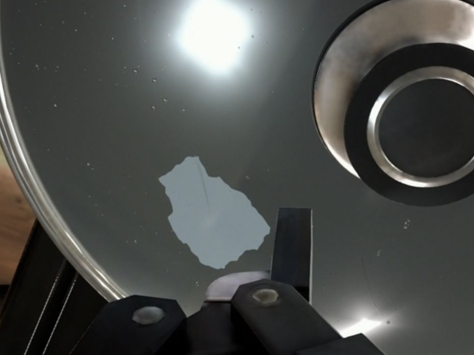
my fingertips and point (x=415, y=89): how far apart? Give it in inches. Digits only.
Answer: 1.6
gripper axis vs point (x=393, y=178): inside 1.1 inches?
Answer: Yes
Distance of point (x=68, y=249) from the gripper fingertips? Give it in inches. Digits only.
Answer: 5.7
